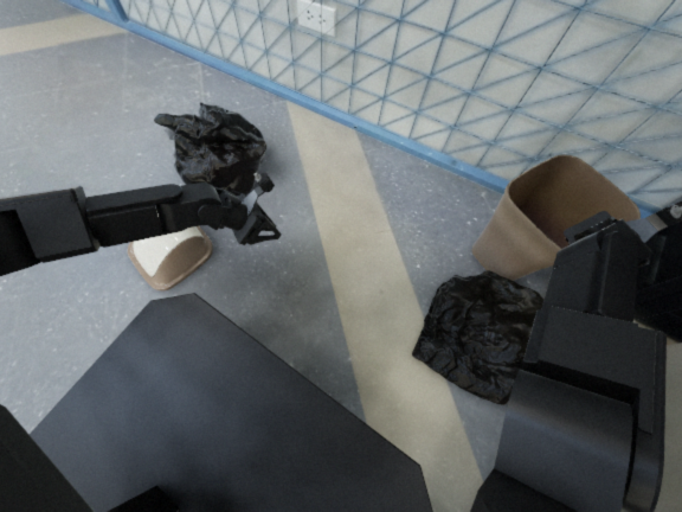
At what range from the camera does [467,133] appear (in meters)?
0.94

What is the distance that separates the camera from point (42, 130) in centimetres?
103.9

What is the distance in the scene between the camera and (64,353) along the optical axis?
746 millimetres

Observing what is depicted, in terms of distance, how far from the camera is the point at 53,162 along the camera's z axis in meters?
0.98

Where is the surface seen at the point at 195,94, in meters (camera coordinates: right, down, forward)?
(-0.553, -0.610, 1.147)

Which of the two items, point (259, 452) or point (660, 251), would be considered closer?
point (259, 452)

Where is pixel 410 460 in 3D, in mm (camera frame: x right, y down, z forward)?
(101, 314, 512)

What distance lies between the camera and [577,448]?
0.30 metres

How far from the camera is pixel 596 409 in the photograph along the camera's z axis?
32.0 centimetres

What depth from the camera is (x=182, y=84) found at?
116.4 centimetres

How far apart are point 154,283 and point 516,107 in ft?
3.34

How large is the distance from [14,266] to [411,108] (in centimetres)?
99.0

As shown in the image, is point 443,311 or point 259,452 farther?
point 443,311

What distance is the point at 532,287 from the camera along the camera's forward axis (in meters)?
0.91

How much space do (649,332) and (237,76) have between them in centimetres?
131.3

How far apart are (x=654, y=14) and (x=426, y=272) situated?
2.001 ft

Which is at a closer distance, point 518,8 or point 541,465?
point 541,465
